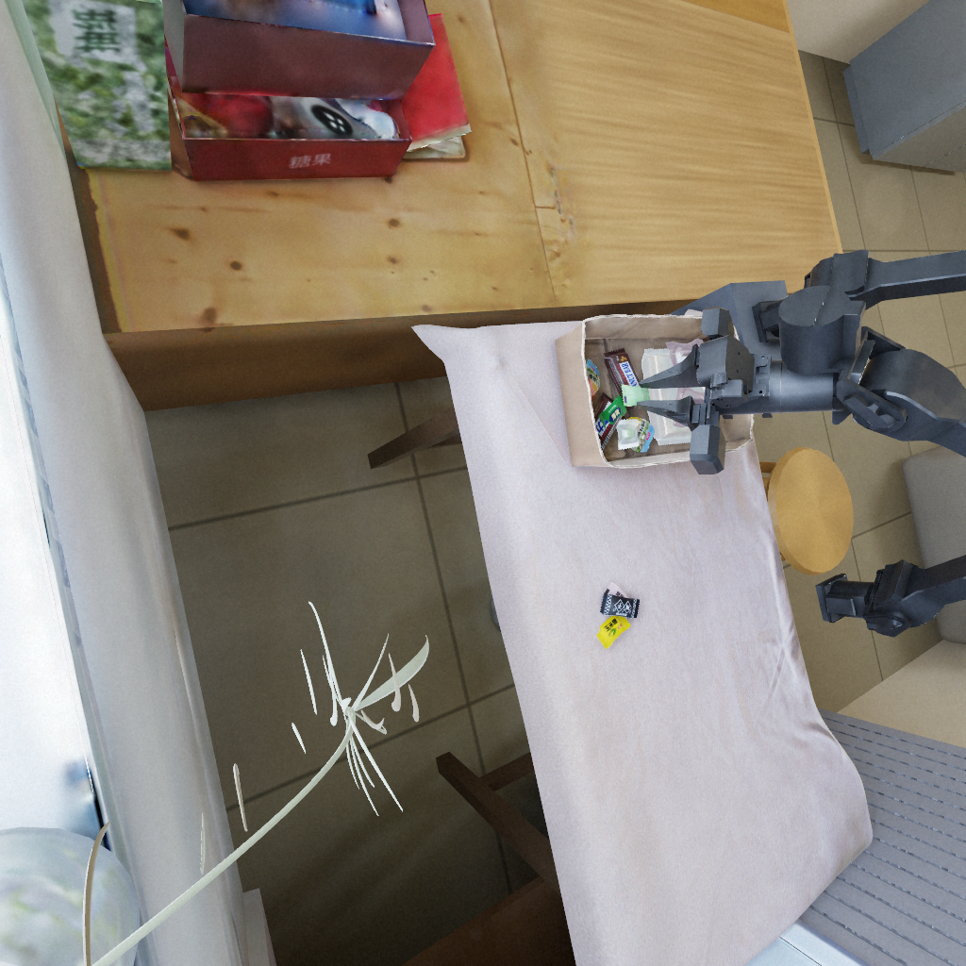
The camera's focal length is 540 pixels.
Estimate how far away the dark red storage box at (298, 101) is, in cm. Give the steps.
Real span ~ 19.3 cm
Edge pixels: (298, 27), (298, 179)
Span in the image = 179 - 27 = 152 px
Depth = focal length * real span / span in the image = 540 * 19.3 / 152 = 68.6 cm
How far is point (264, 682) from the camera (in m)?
1.138
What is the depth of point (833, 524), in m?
1.331
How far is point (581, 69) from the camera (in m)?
1.093
